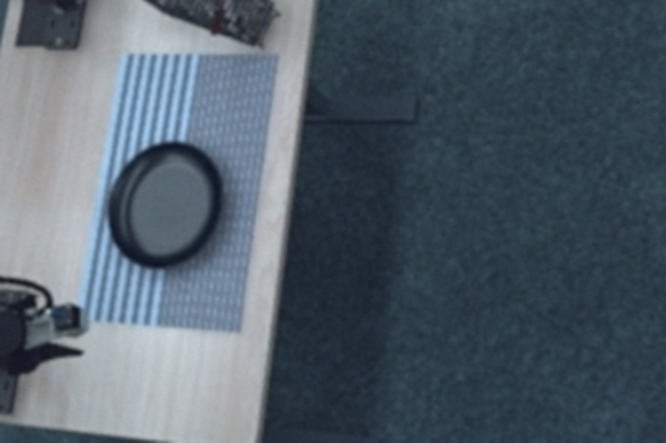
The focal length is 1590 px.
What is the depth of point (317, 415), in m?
3.03
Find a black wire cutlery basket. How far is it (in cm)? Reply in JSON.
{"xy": [180, 15], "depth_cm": 258.5}
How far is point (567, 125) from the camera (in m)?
3.01
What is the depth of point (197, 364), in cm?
243.6
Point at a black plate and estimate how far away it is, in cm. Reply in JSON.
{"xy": [168, 200], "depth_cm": 254.8}
